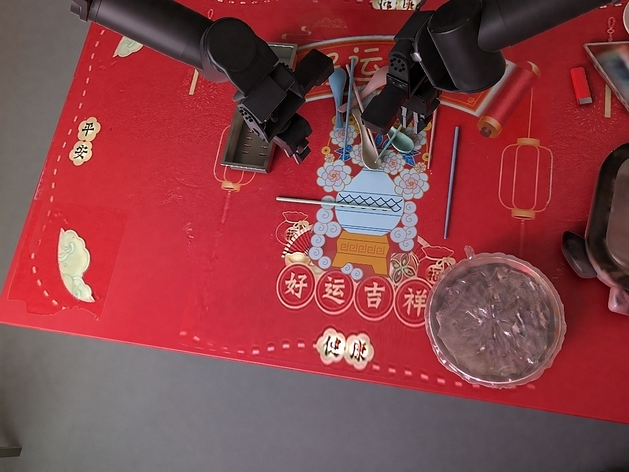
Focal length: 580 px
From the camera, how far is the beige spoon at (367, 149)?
1148 mm
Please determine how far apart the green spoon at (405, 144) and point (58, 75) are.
1738 mm
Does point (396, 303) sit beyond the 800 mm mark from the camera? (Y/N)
Y
